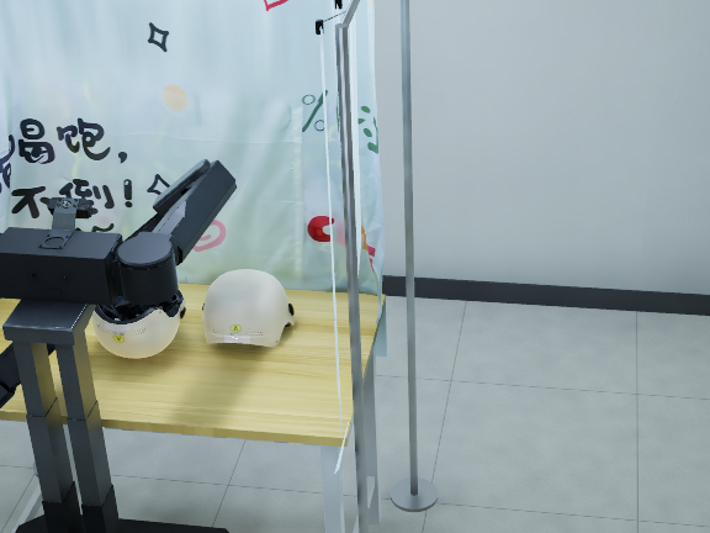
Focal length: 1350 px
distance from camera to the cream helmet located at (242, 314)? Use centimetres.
The cream helmet located at (242, 314) sits about 328 cm away.
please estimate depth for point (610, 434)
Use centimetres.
Looks like 417 cm.
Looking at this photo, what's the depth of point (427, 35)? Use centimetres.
About 436 cm from the camera.
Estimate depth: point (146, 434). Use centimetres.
Approximately 426 cm.
